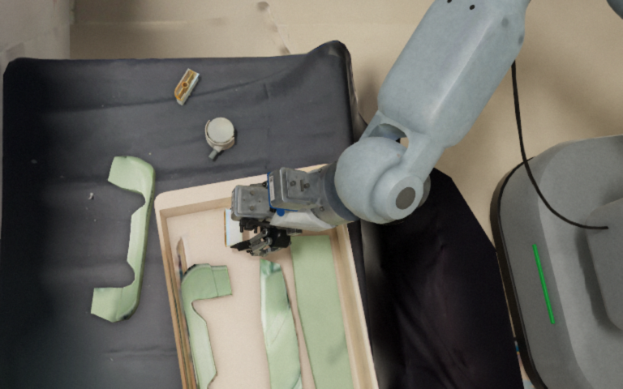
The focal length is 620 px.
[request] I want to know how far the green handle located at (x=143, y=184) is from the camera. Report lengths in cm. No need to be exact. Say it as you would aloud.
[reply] ninety-eight centimetres
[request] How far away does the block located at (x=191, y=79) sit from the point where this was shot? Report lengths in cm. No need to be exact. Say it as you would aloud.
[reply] one hundred five centimetres
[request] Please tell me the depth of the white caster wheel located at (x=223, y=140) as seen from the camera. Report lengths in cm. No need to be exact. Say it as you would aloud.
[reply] one hundred centimetres
